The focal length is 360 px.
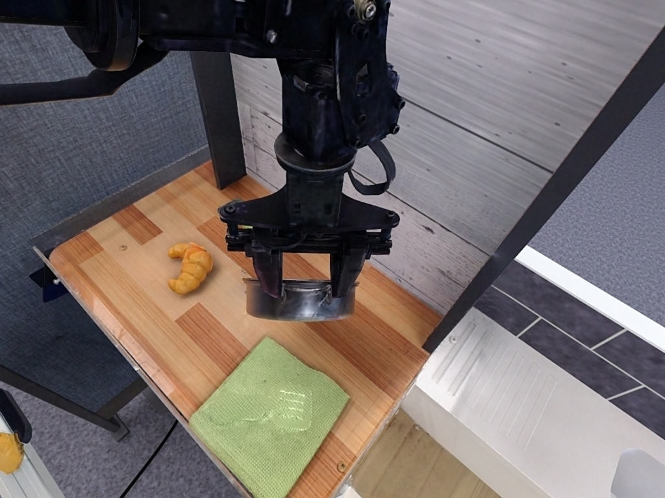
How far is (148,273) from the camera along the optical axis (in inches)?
15.76

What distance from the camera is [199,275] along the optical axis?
385 mm

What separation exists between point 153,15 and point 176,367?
0.323 m

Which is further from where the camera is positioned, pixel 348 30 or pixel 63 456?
pixel 63 456

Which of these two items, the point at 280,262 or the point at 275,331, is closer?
the point at 280,262

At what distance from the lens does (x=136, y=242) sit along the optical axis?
42.3cm

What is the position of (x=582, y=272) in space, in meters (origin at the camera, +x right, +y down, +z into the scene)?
(0.834, 0.077, 1.216)

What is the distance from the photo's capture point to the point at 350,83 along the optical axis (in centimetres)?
13.5

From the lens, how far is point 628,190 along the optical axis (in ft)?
4.873

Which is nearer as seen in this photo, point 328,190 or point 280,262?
point 328,190

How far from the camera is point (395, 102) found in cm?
16.0

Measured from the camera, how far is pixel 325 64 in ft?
0.517

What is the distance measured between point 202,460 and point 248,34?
3.020 feet

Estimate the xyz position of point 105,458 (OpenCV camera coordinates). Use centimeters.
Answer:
(-49.9, 46.0, 80.0)

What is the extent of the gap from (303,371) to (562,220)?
1358 millimetres

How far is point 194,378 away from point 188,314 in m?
0.068

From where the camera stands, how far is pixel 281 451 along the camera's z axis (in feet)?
0.997
